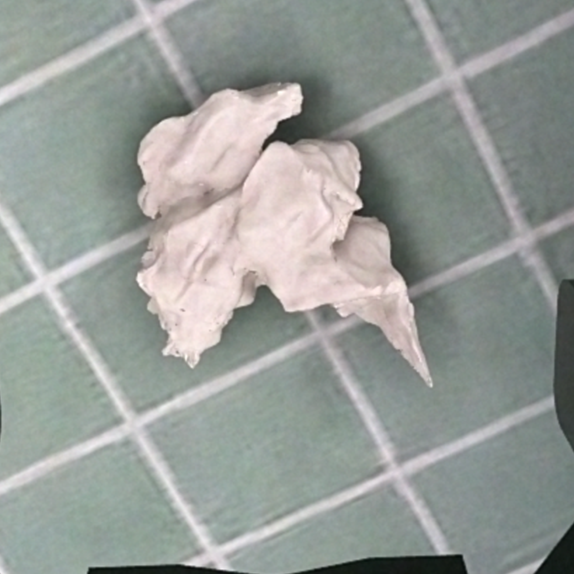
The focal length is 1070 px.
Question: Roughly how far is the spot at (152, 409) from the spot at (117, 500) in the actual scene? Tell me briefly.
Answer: Around 25 mm.

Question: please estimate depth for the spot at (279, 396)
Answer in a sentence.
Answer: I'd say 239 mm.

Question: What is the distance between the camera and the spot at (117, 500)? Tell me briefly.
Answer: About 248 mm from the camera.

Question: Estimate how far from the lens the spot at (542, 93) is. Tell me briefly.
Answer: 215 mm or so.

